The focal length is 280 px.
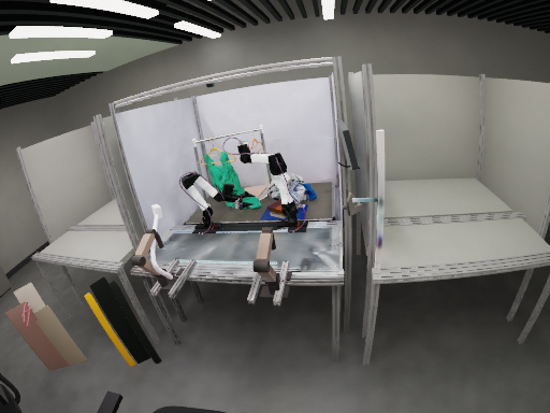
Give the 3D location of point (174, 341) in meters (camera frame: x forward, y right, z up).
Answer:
(1.899, -0.763, -1.024)

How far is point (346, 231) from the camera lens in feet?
4.95

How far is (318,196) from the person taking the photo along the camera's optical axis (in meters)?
2.26

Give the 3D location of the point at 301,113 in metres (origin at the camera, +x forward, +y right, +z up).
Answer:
(2.315, 0.223, 0.788)

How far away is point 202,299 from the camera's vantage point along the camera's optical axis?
2.36 meters

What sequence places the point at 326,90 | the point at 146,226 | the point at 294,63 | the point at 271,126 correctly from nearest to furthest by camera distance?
1. the point at 294,63
2. the point at 146,226
3. the point at 326,90
4. the point at 271,126

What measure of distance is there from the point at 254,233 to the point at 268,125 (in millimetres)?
1068

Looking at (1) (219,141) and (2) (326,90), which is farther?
(1) (219,141)

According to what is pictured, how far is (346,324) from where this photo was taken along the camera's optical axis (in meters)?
1.82

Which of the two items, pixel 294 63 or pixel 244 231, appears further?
pixel 244 231

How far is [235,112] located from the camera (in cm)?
241.6

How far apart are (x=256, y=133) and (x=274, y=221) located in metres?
0.91

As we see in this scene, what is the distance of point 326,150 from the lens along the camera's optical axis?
240.9cm

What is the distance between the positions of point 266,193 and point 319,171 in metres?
0.52

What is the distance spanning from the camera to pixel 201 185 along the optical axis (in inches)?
73.19

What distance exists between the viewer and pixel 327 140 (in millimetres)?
2371

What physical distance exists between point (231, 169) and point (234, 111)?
0.62 m

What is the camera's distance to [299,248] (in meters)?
1.59

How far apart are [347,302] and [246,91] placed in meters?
1.86

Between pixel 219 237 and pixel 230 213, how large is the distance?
0.37 metres

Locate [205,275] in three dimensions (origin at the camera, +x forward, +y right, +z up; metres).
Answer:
(1.457, -0.370, -0.370)

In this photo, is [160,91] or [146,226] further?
[146,226]

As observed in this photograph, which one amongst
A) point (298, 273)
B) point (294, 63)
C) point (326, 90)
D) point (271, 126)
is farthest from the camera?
point (271, 126)
